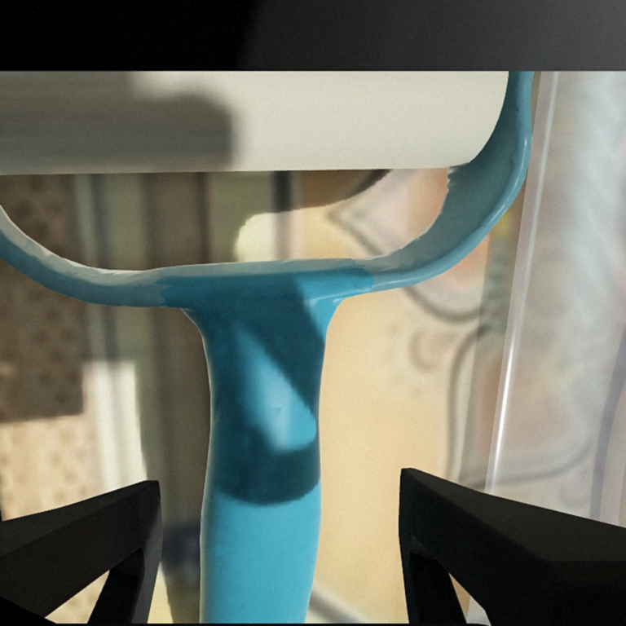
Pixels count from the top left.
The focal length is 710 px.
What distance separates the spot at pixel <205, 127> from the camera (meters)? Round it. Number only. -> 0.12
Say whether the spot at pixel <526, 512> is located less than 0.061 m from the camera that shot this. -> no
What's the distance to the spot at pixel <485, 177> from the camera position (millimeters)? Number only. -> 148
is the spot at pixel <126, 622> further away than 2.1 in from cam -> yes
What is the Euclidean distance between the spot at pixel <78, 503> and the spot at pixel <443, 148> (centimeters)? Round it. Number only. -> 9
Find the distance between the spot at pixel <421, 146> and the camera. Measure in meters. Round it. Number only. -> 0.14
